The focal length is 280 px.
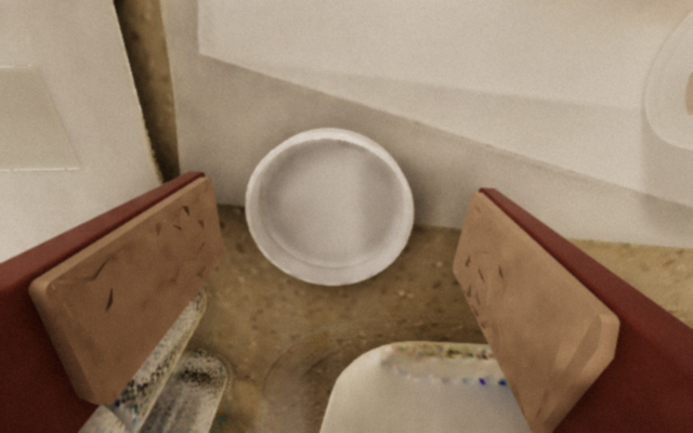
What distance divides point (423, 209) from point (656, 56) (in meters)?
0.060

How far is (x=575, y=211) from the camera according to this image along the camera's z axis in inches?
3.17

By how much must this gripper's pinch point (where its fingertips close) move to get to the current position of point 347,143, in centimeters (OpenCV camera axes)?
(0.2, -2.1, 0.1)

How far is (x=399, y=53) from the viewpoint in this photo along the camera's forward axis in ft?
0.209

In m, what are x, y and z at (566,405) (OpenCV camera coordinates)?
(0.028, 0.024, 0.036)

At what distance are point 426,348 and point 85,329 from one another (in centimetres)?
8.9

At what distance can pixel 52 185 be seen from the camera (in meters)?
0.082

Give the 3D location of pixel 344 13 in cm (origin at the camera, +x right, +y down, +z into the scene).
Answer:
(0.0, -4.4, 6.1)

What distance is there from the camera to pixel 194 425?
0.302 feet

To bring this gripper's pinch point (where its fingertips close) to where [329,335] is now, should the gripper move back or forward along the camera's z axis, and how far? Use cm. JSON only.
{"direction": "forward", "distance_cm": 3.7}

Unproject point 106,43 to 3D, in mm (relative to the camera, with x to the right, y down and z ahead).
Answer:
(-54, -39, 64)

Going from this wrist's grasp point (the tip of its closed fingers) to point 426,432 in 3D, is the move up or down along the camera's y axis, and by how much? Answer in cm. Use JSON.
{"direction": "down", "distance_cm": 4.9}

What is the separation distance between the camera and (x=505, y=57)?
6.3 cm

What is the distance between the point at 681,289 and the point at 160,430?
170mm

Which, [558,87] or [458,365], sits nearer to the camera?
[558,87]

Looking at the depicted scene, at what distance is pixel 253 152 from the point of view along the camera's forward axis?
0.245ft

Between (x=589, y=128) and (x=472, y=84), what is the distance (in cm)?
3.2

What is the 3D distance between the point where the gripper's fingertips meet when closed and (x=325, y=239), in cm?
1.5

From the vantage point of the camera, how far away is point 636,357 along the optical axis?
2.8cm

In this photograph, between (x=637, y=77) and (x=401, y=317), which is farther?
(x=401, y=317)

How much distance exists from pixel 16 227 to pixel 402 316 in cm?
12.9

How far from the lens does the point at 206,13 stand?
0.202 feet

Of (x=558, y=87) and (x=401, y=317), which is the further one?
(x=401, y=317)

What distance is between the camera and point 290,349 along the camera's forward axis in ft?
0.363
